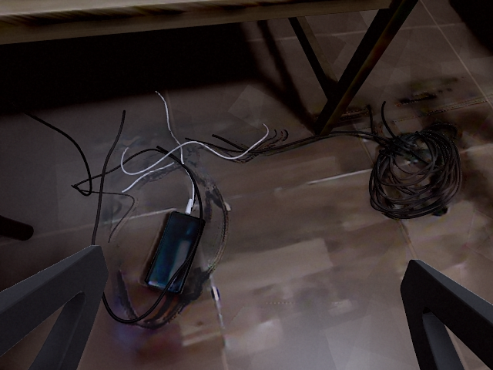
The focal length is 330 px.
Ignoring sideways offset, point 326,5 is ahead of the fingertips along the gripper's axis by 0.408 metres.
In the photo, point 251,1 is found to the left of the gripper.
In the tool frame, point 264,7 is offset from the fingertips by 0.001 metres right, 0.058 metres up and 0.373 metres forward.
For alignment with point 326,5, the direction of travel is right.
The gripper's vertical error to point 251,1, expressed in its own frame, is 0.065 metres up.
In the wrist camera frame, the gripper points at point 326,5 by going up.
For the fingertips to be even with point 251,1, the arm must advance 0.361 metres.
